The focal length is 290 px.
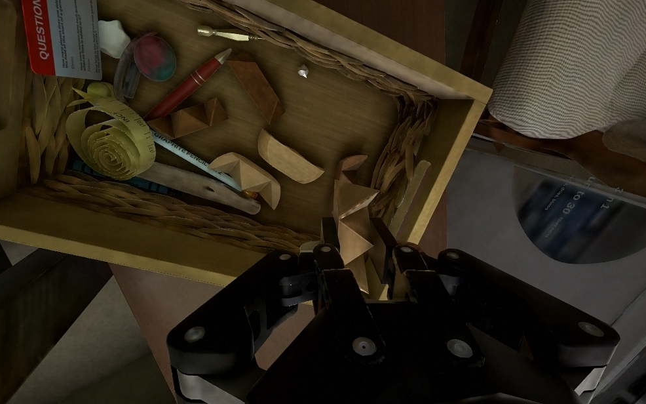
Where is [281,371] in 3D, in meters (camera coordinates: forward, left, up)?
(0.075, 0.011, -0.043)

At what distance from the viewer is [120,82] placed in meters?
0.246

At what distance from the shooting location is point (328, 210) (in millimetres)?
324

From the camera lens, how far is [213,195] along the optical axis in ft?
0.928

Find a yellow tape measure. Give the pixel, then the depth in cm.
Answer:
[125,144], 23.2 cm

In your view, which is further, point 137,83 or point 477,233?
point 477,233

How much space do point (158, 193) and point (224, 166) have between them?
7.7 centimetres

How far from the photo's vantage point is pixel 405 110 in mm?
283

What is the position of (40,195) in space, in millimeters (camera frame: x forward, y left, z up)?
(216, 212, 5)

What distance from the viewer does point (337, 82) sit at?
281mm

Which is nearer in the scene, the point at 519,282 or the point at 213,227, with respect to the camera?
the point at 519,282

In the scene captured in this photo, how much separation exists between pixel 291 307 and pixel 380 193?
0.192 meters

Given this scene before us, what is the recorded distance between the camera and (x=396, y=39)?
28.7 cm

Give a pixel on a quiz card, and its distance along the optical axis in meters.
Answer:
(61, 53), 0.190 meters

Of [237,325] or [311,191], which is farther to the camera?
[311,191]

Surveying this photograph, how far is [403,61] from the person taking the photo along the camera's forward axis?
0.181 metres

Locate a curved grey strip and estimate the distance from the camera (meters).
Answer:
(130, 50), 0.238 meters

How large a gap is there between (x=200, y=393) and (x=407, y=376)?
0.057 meters

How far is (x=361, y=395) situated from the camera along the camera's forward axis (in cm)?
6.9

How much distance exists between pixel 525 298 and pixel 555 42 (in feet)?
1.530

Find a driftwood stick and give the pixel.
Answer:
(194,183)
